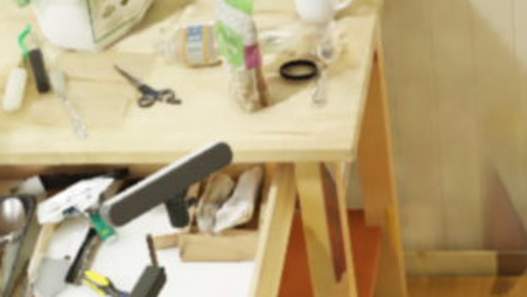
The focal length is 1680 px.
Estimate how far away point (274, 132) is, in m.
2.614
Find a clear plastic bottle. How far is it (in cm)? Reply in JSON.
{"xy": [188, 50], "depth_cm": 274.5}
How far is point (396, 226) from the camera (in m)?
3.394
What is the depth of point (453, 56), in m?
3.283
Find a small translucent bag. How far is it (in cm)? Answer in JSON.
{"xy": [244, 190], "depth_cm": 275.4}
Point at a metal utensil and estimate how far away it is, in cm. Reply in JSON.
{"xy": [79, 134], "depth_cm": 267.5}
